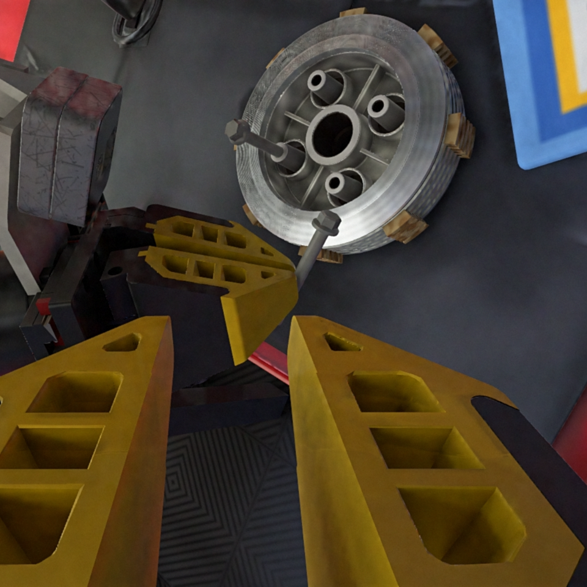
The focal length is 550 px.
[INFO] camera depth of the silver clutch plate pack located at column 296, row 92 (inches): 11.1
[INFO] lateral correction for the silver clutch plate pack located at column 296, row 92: right
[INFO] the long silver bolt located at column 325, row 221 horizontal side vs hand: right
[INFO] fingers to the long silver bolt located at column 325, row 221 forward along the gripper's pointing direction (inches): 4.0
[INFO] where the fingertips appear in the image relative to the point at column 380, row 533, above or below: above
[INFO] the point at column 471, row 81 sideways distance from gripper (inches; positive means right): 4.4
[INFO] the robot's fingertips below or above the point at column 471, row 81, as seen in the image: below
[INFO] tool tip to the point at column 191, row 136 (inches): 10.9
